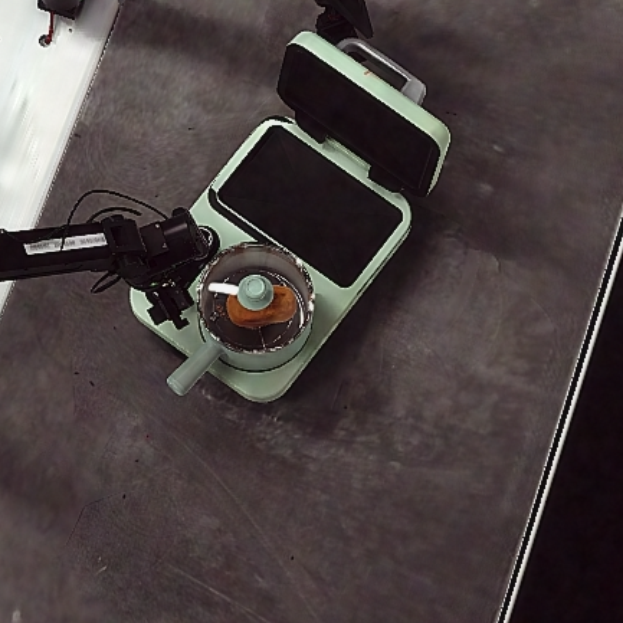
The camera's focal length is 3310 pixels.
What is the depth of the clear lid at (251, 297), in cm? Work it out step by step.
Real size ≈ 15.5 cm
Opposite edges: (197, 297), (313, 297)
Size in pixels = 313 - 197 = 116 px
Depth = focal length · real size / size in pixels = 3310 · 15.5 / 116 = 442.3 cm
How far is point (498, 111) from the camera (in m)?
4.682
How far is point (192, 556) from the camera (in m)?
4.463
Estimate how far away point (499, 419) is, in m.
4.529
